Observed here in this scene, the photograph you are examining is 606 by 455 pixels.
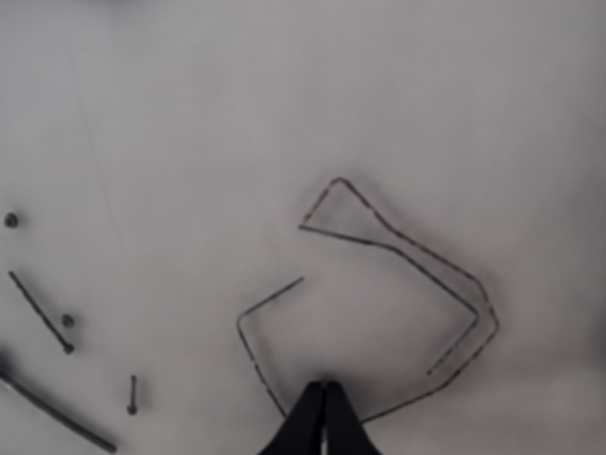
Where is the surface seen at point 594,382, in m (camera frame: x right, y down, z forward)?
(0.087, 0.048, 0.103)

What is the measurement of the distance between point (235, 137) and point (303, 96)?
0.052ft

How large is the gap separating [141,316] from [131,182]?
3.5 centimetres

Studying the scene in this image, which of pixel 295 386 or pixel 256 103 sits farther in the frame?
pixel 295 386

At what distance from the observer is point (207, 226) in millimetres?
91

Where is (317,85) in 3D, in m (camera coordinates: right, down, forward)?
(0.003, -0.027, 0.079)

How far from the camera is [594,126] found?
0.252ft

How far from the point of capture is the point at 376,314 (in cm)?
9.7

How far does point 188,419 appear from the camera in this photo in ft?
0.375

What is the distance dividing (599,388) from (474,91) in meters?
0.099

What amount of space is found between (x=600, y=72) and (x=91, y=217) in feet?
0.392

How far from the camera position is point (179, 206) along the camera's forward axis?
0.295 ft

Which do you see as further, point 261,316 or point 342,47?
point 261,316

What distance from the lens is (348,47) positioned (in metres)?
0.076

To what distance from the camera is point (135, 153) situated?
86mm

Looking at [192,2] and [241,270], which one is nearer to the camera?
[192,2]

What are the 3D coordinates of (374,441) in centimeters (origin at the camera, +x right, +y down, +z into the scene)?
(2.0, 6.2, 11.3)

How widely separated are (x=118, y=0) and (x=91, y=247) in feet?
0.186

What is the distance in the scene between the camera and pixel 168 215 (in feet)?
0.298

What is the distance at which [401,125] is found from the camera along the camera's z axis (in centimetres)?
8.1

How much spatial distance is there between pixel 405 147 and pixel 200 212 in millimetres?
45
